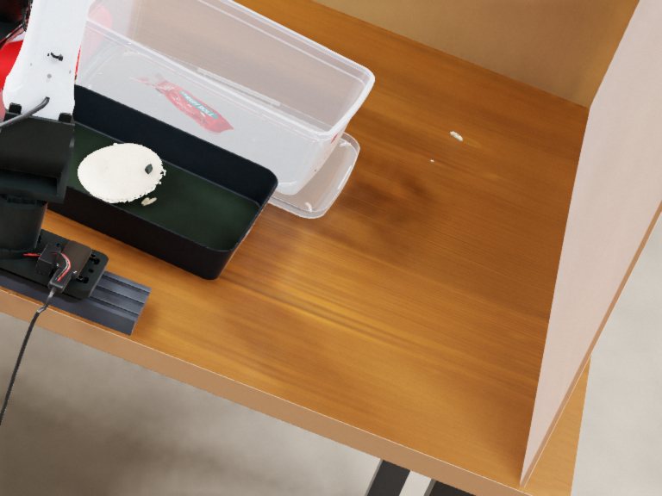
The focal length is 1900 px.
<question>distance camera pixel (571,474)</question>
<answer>The camera is 1.89 m from pixel (571,474).</answer>
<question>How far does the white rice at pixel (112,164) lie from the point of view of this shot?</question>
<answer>The depth is 2.04 m.</answer>
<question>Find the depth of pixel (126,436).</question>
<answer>2.88 m, roughly.</answer>
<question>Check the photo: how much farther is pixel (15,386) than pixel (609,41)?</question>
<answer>Pixel (15,386) is 0.43 m farther back.</answer>
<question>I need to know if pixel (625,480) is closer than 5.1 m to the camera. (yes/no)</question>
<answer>yes</answer>
